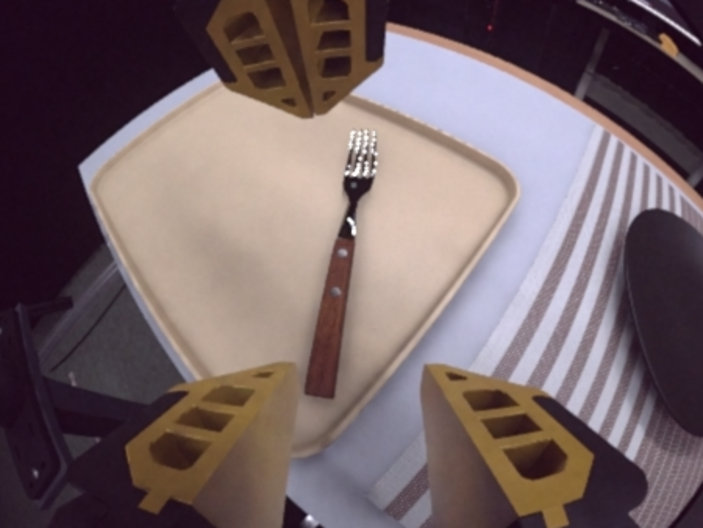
camera to the point at (x=213, y=328) longer than camera to the point at (x=392, y=100)? nope
camera to the point at (x=452, y=177) longer than camera to the fork seen at (x=339, y=264)? yep
camera to the black plate seen at (x=658, y=250) longer than camera to the point at (x=667, y=419)? yep
camera to the point at (x=219, y=236) longer than camera to the point at (x=164, y=314)? yep
How far away does the point at (x=699, y=283) sit from the point where this was shot in inches? No need to be exact. 6
